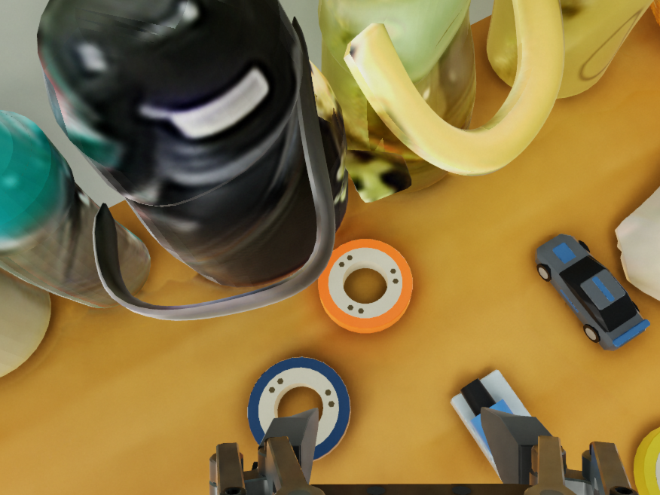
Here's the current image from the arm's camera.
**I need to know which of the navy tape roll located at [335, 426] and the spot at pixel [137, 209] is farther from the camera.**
the navy tape roll located at [335, 426]

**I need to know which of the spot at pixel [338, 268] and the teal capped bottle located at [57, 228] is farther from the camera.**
the spot at pixel [338, 268]

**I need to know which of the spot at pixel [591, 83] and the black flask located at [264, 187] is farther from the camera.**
the spot at pixel [591, 83]

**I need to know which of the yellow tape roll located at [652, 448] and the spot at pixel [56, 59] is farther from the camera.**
the yellow tape roll located at [652, 448]

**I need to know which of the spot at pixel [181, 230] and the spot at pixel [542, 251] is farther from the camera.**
the spot at pixel [542, 251]

